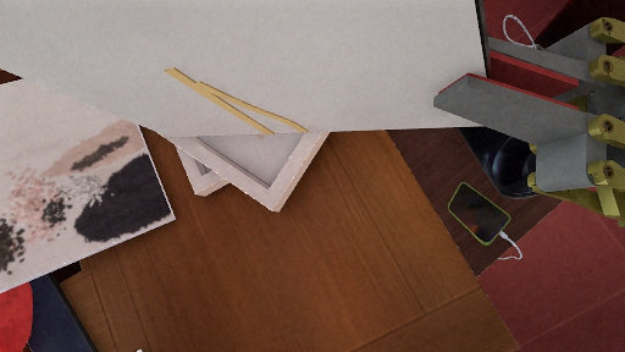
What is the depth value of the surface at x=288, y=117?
roughly 8.6 inches
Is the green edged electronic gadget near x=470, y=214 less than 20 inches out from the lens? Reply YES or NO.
NO
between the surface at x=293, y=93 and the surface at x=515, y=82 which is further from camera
the surface at x=293, y=93
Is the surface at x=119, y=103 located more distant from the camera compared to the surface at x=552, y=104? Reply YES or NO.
YES
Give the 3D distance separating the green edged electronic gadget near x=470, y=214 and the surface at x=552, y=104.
roughly 21.0 inches
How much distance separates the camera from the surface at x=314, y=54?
roughly 5.4 inches
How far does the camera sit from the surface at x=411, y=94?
roughly 6.2 inches
